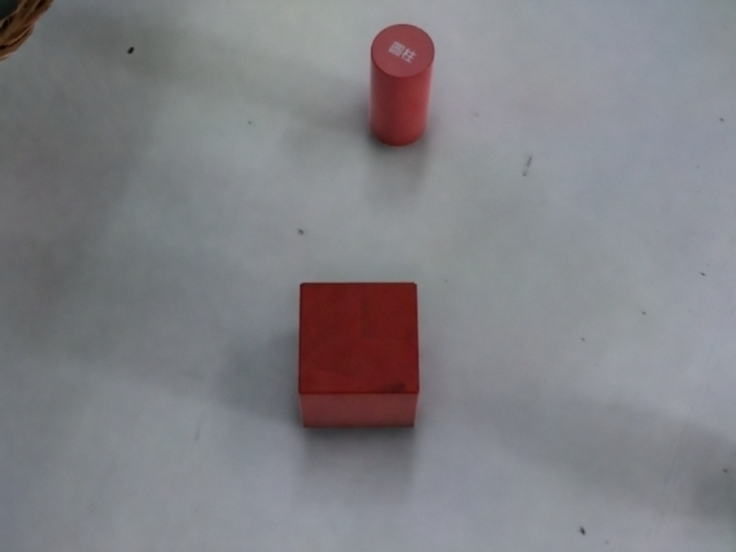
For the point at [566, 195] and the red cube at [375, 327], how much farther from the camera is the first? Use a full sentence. How much farther the point at [566, 195] is than the red cube at [375, 327] from the camera: 3.2 inches.
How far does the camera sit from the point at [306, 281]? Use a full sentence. In camera coordinates, the point at [306, 281] has a depth of 23.6 inches.
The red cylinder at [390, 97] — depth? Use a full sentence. Measured from the camera, the red cylinder at [390, 97] is 23.2 inches away.
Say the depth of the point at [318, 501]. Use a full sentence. The scene depth at the point at [318, 501] is 22.0 inches.
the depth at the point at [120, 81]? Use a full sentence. The camera is separated from the point at [120, 81] by 25.2 inches.
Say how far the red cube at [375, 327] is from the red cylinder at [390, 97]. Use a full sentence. The distance from the red cube at [375, 327] to the red cylinder at [390, 97] is 4.5 inches.
